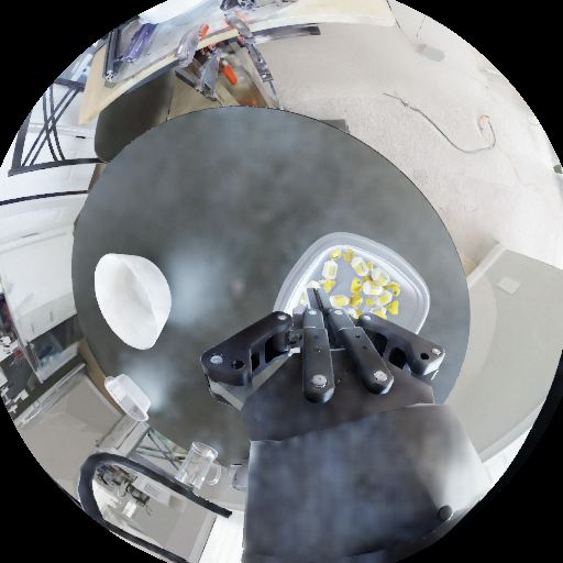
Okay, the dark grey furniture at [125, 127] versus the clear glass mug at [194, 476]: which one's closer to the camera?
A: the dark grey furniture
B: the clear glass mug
B
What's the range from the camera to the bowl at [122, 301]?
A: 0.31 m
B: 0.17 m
A
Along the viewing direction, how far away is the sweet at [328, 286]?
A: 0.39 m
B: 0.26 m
B
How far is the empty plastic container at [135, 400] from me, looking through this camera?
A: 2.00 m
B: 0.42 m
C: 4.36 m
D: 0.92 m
B
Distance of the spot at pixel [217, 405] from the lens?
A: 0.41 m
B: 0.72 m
A
